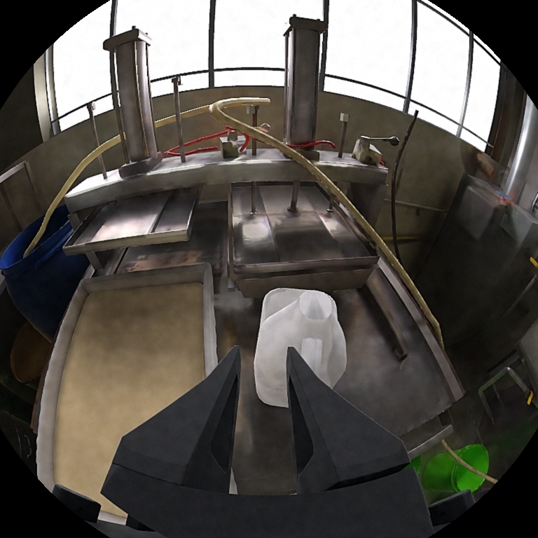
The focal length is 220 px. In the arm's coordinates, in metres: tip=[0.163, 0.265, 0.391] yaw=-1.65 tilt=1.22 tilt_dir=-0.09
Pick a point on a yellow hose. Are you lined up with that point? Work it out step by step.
Yellow hose: at (343, 199)
Spot straight below the gripper: (261, 419)
Offset right in the picture ≈ 0.179 m
Offset up in the picture ≈ 0.395 m
Picture right, in the arm's axes = (cos(yaw), sin(yaw)) = (cos(-1.65), sin(-1.65)) = (-0.079, -0.997)
Picture up, in the arm's axes = (-sin(yaw), cos(yaw)) = (0.997, -0.079)
Move = offset right · picture right + offset up · picture up = 0.179 · (-0.079, -0.997) + 0.395 · (0.997, -0.079) = (0.380, -0.210) m
Goal = tip + move = (0.163, 0.265) + (0.380, -0.210) = (0.543, 0.055) m
Distance to move = √(0.380² + (-0.210)²) = 0.434 m
Lined up (within 0.02 m)? 0.434 ≥ 0.02, so no
